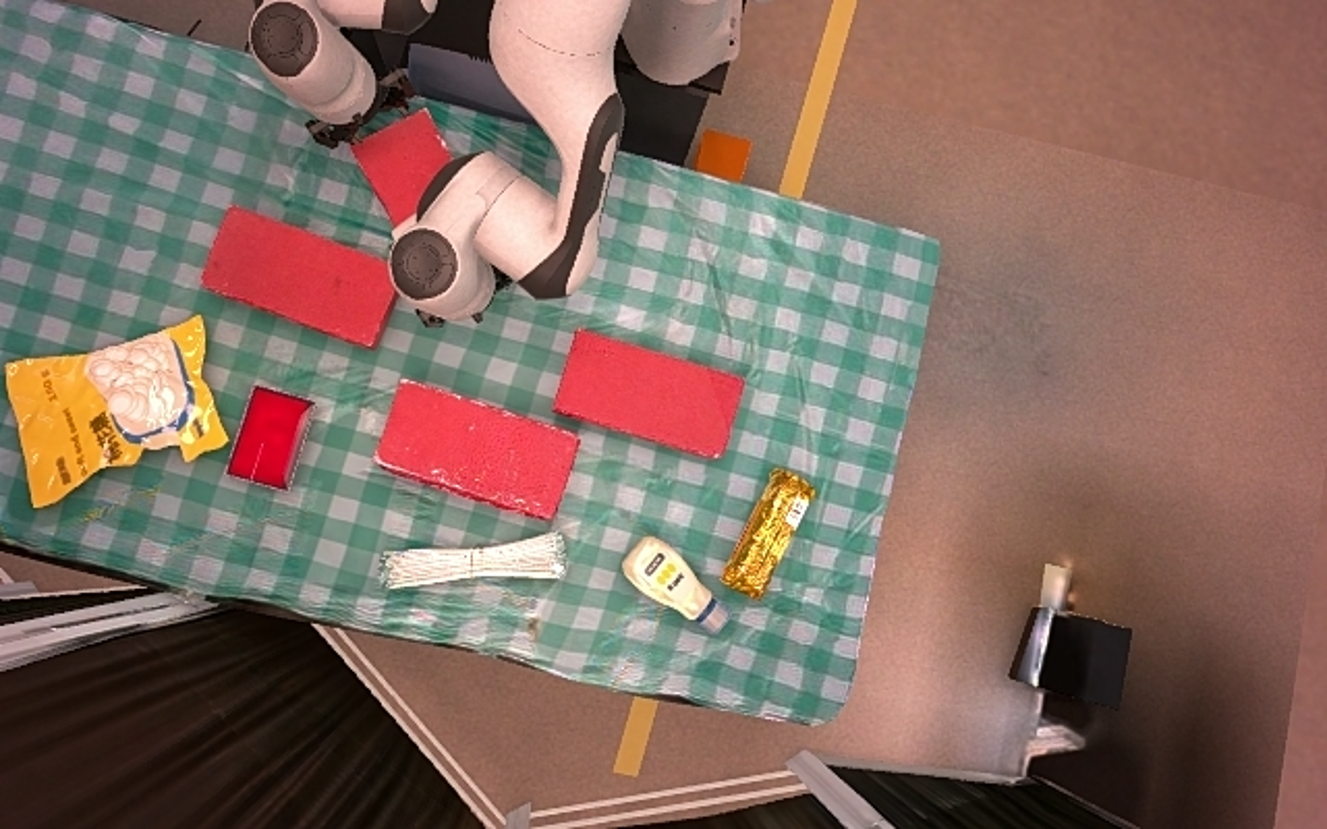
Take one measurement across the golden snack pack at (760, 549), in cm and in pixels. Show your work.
Real size ≈ 17.7 cm
Edge pixels: (741, 592), (797, 474)
Size in the image = sqrt((797 - 741)^2 + (592 - 474)^2) = 131 px
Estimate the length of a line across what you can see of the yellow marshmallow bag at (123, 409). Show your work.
Real size ≈ 23.6 cm
Edge pixels: (21, 436), (209, 388)
Size in the image = sqrt((209 - 21)^2 + (436 - 388)^2) = 194 px
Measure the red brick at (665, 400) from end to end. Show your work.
Real size ≈ 23.4 cm
Edge pixels: (564, 369), (733, 421)
Size in the image = sqrt((733 - 564)^2 + (421 - 369)^2) = 177 px
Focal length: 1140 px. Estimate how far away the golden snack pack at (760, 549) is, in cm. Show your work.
Depth = focal length * real size / size in the image = 1140 * 17.7 / 131 = 154.0 cm
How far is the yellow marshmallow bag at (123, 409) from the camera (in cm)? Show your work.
Depth = focal length * real size / size in the image = 1140 * 23.6 / 194 = 138.7 cm
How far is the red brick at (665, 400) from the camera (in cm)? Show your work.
Depth = focal length * real size / size in the image = 1140 * 23.4 / 177 = 150.7 cm
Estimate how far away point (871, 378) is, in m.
1.580
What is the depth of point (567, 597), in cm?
151.2
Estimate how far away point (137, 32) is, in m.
1.526
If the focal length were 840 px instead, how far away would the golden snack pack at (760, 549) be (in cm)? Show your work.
Depth = focal length * real size / size in the image = 840 * 17.7 / 131 = 113.5 cm
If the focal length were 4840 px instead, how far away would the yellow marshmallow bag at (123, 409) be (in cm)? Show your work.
Depth = focal length * real size / size in the image = 4840 * 23.6 / 194 = 588.8 cm
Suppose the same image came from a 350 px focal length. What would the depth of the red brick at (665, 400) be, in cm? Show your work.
Depth = focal length * real size / size in the image = 350 * 23.4 / 177 = 46.3 cm
